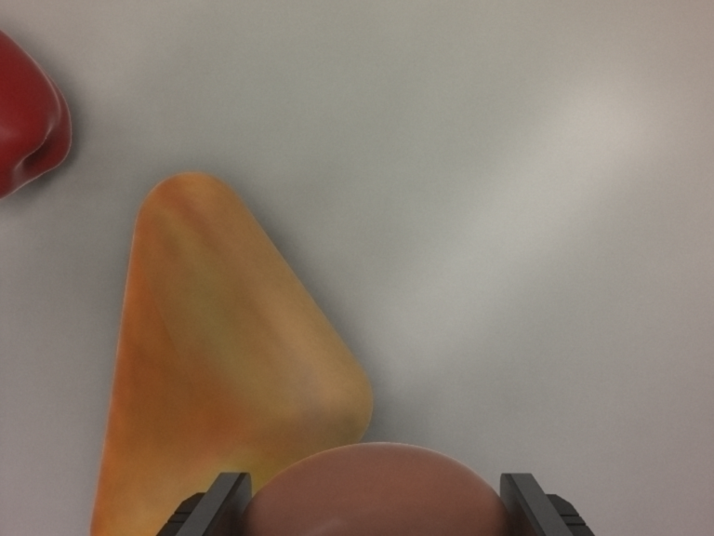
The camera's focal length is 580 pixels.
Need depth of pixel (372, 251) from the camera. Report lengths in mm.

224

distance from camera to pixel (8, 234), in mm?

226

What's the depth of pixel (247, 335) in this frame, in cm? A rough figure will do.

17

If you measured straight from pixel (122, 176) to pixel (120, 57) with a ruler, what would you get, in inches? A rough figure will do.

2

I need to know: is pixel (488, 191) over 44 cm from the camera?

No.

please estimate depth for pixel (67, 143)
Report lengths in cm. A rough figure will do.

20

